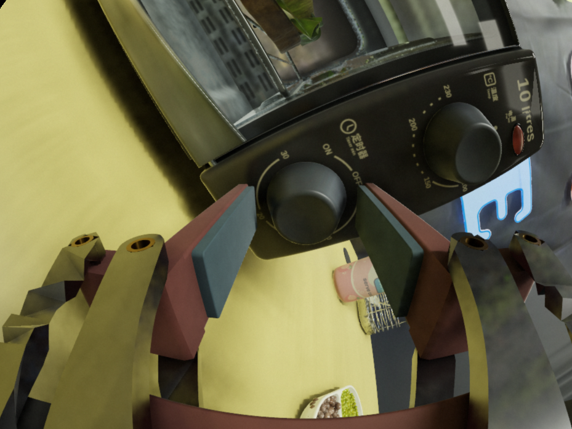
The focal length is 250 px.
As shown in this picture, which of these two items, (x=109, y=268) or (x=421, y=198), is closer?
(x=109, y=268)

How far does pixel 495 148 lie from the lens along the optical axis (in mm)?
72

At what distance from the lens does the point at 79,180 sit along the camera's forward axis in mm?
75

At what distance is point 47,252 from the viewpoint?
0.181ft

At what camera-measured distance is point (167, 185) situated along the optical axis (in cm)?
12.5

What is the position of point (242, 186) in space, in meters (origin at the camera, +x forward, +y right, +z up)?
(0.101, -0.018, 0.011)

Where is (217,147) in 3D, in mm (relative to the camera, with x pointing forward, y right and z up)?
(109, -32, 31)

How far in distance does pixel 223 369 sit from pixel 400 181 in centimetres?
12.9

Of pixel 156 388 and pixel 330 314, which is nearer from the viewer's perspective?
pixel 156 388

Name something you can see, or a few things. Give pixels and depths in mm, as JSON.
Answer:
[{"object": "silver wire basket", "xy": [368, 325], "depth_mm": 451}]

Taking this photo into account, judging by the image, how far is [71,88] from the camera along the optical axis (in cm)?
7.5

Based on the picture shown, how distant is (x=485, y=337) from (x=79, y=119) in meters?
0.141

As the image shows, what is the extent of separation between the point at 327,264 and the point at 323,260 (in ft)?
0.053

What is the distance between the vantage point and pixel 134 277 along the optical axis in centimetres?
3.1

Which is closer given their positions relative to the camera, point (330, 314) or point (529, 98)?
point (529, 98)

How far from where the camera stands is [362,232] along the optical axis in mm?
94

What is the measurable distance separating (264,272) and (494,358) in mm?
184

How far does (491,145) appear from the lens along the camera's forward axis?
72 mm
